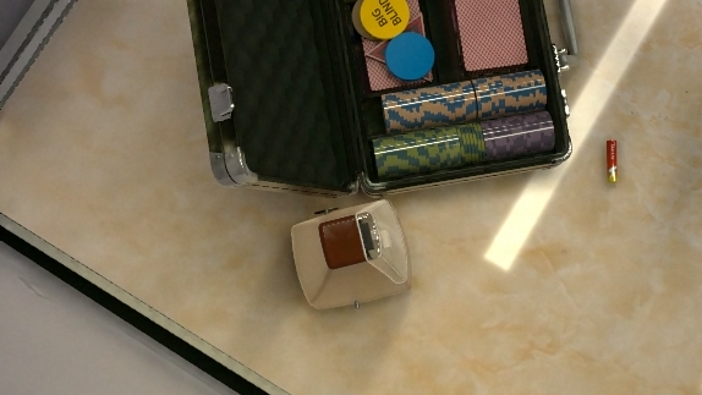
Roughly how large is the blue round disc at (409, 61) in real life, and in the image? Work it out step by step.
Real size ≈ 5.1 cm
Edge pixels: (409, 31), (409, 81)
Size in pixels = 81 − 31 = 50 px
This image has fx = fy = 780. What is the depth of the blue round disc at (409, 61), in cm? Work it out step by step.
Depth = focal length × real size / size in pixels = 780 × 5.1 / 50 = 79.6 cm
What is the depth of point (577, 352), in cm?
77.6
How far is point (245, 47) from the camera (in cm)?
62.9
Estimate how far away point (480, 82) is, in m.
0.76
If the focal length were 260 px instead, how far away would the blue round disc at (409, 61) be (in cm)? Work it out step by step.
Depth = focal length × real size / size in pixels = 260 × 5.1 / 50 = 26.5 cm
